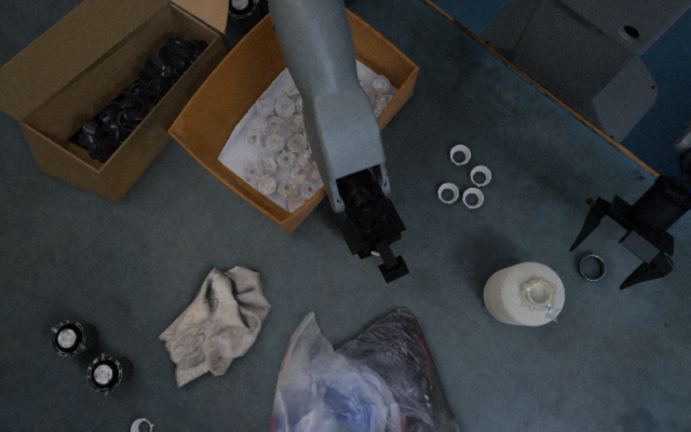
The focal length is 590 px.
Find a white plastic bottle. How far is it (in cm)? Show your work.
Pixel: (526, 286)
Opposite edges: (524, 262), (524, 325)
Size in pixels = 325 - 262 = 63 px
True size ~ 9.7 cm
Depth = focal length * true size / size in pixels = 590 * 9.7 / 63 = 90.8 cm
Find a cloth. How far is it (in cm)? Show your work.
Pixel: (238, 294)
Opposite edges: (176, 378), (260, 272)
Size in pixels = sqrt((260 - 176)**2 + (378 - 272)**2) = 135 px
True size ~ 24.6 cm
Depth = focal length * true size / size in pixels = 590 * 24.6 / 135 = 107.5 cm
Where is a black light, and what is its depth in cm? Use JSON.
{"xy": [111, 375], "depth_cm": 103.7}
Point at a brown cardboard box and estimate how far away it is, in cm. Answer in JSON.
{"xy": [203, 143], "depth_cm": 110.9}
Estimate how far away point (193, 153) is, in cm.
102.3
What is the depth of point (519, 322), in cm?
92.2
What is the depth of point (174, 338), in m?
1.103
